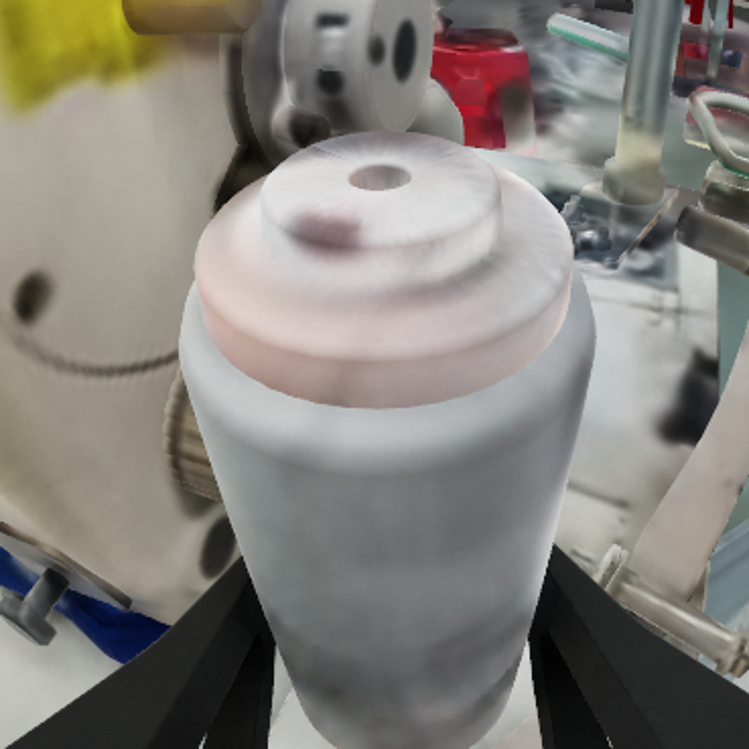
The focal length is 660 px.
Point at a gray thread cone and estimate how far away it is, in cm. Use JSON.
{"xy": [467, 354], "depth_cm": 4.8}
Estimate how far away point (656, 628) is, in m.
0.185
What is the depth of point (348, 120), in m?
0.149
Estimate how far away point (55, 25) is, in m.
0.085
